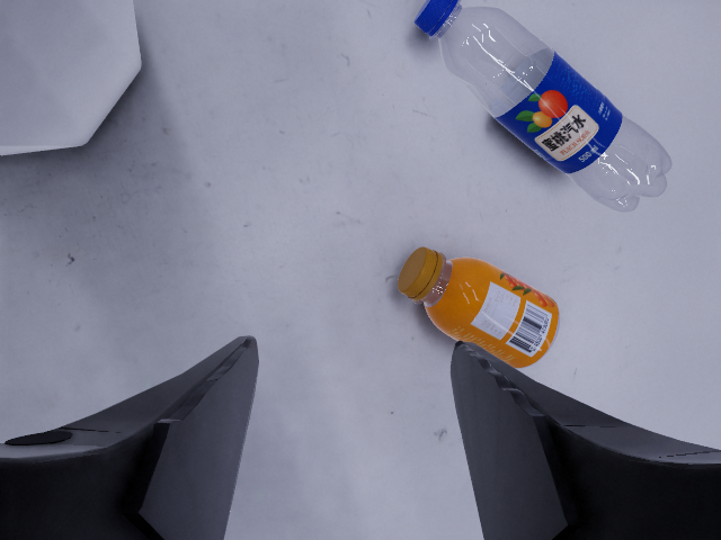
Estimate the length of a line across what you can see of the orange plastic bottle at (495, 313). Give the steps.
Real size ≈ 10.5 cm
Edges: (429, 280), (554, 342)
Apparent size = √((554 - 429)² + (342 - 280)²) = 140 px
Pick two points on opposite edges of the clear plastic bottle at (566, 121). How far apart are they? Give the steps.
Real size ≈ 21.3 cm
Edges: (443, 14), (654, 197)
Apparent size = √((654 - 443)² + (197 - 14)²) = 279 px
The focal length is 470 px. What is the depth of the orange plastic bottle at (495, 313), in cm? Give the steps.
Distance from the camera = focal length · real size / apparent size = 470 · 10.5 / 140 = 35.2 cm
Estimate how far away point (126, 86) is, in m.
0.306
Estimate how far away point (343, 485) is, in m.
0.388
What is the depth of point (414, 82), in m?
0.366
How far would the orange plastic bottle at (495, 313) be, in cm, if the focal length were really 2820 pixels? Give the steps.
Distance from the camera = focal length · real size / apparent size = 2820 · 10.5 / 140 = 211.5 cm
